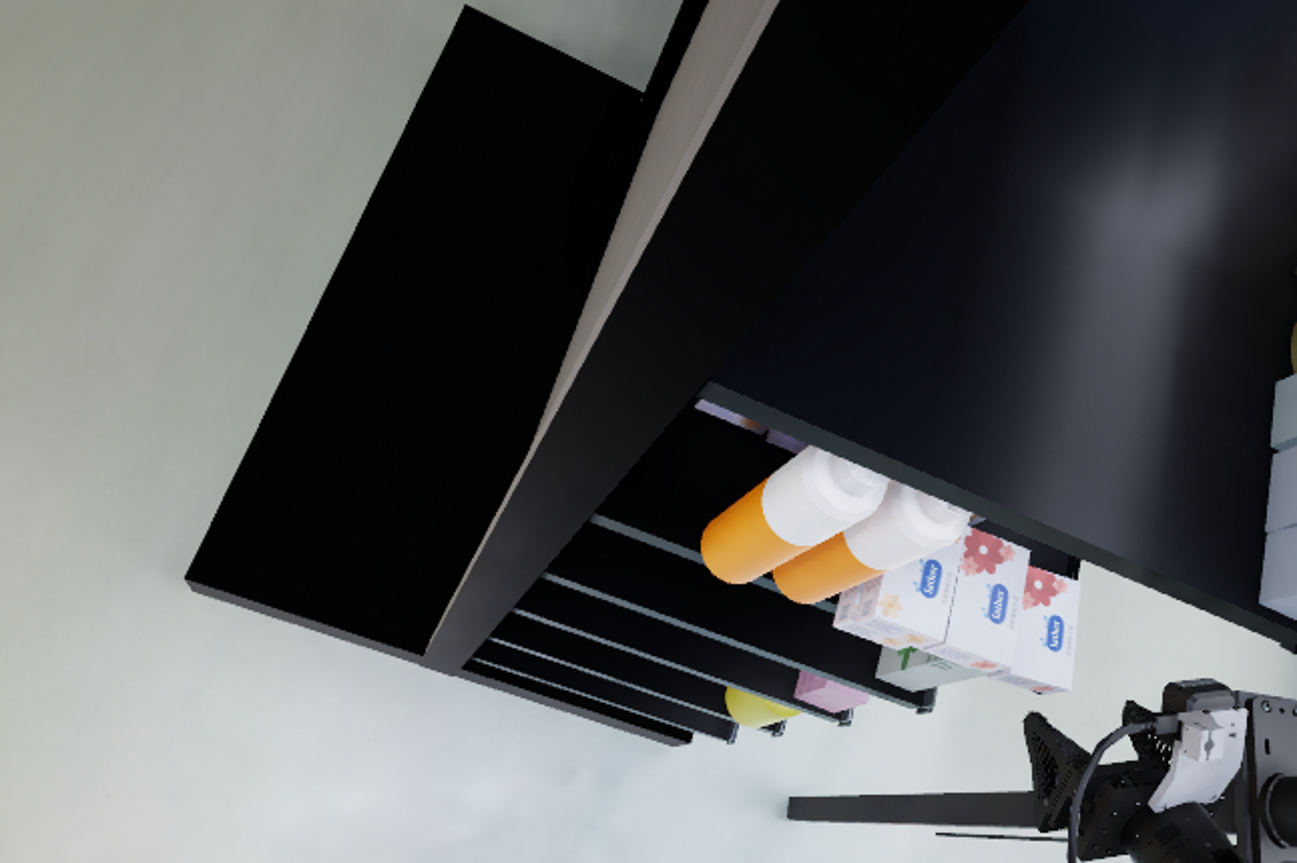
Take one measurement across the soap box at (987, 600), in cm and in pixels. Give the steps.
Real size ≈ 10.3 cm
Edges: (965, 663), (1008, 542)
Apparent size = √((1008 − 965)² + (663 − 542)²) = 128 px
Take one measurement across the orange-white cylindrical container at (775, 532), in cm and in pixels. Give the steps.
Real size ≈ 5.4 cm
Edges: (749, 491), (791, 557)
Apparent size = √((791 − 749)² + (557 − 491)²) = 78 px
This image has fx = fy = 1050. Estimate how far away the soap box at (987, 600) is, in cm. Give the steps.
Distance = focal length × real size / apparent size = 1050 × 10.3 / 128 = 84.5 cm
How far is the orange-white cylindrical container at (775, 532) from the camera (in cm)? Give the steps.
Distance = focal length × real size / apparent size = 1050 × 5.4 / 78 = 72.7 cm
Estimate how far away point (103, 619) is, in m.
1.627
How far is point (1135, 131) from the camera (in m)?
0.711
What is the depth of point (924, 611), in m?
0.794
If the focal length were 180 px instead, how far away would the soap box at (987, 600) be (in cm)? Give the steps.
Distance = focal length × real size / apparent size = 180 × 10.3 / 128 = 14.5 cm
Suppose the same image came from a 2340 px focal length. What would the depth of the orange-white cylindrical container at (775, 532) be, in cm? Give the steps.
Distance = focal length × real size / apparent size = 2340 × 5.4 / 78 = 162.0 cm
